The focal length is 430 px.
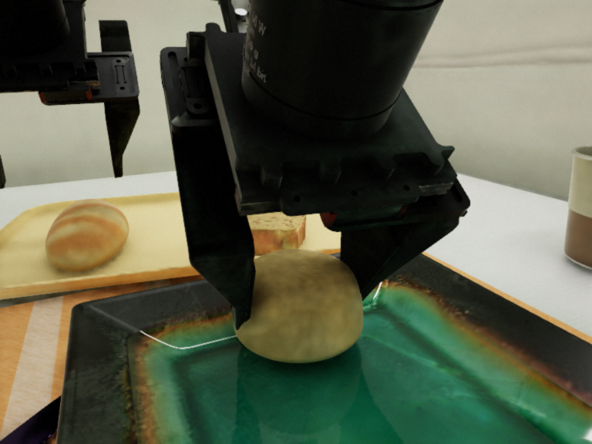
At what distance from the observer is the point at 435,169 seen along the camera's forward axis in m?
0.151

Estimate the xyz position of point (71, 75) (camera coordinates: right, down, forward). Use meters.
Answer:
(-0.146, -0.096, 0.279)

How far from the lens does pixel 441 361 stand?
202mm

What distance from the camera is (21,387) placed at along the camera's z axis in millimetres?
201

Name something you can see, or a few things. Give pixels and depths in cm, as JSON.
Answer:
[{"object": "long striped bread", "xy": [98, 240], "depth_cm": 32.0}, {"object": "small round bread", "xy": [294, 297], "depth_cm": 18.5}]

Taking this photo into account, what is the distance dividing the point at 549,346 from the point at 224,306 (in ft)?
0.520

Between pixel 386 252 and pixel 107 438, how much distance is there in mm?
125

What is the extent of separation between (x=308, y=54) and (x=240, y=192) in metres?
0.045

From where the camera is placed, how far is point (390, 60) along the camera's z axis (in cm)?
12.3

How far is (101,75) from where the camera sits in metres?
0.303

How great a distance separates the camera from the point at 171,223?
0.419m

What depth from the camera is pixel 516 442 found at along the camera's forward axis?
15.7cm

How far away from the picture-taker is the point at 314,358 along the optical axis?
0.615ft

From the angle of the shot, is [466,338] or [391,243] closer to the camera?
[391,243]

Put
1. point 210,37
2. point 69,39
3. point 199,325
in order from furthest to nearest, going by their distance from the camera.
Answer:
point 69,39 > point 199,325 > point 210,37

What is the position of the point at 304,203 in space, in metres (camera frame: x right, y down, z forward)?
(0.003, -0.006, 0.135)

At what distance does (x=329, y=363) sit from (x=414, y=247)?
2.72 inches

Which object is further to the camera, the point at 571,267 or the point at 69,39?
the point at 571,267
